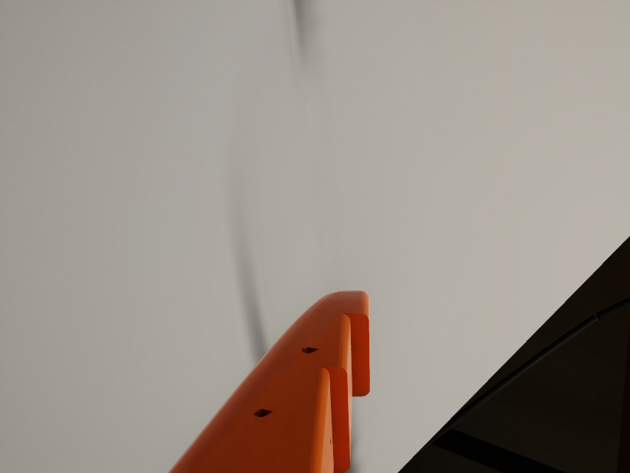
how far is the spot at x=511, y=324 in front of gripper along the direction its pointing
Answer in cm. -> Around 13.6 centimetres.
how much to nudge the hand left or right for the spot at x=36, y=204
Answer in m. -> Left 0.062 metres.
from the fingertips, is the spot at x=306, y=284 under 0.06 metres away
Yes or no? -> No.
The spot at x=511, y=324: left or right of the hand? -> Right.
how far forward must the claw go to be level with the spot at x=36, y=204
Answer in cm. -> Around 2.5 centimetres.
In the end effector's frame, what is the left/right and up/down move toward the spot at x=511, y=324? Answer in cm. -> Right 3.1 centimetres; down 10.8 centimetres.
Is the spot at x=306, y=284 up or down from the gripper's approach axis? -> Down.
